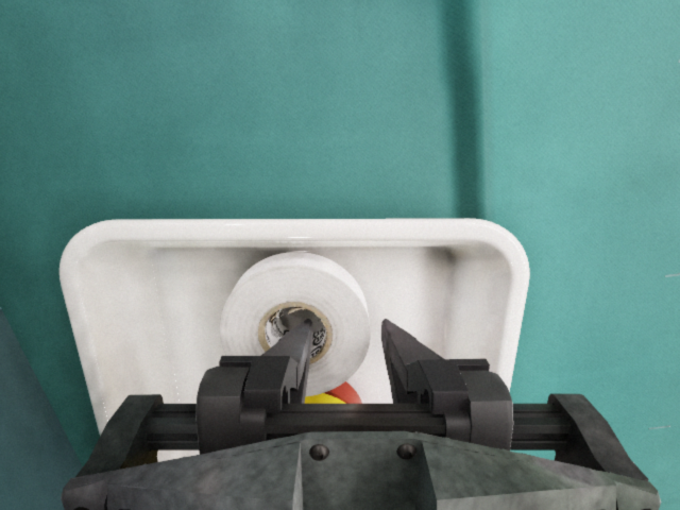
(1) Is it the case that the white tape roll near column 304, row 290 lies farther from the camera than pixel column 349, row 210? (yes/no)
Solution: No
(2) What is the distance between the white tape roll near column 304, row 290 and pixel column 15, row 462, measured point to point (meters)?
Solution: 0.224 m
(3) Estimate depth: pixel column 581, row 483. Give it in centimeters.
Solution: 9.2 cm
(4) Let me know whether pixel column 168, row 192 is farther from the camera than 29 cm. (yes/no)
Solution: No
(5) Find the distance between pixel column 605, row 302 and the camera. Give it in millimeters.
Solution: 223 mm
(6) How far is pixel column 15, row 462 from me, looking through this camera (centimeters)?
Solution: 24.1 cm
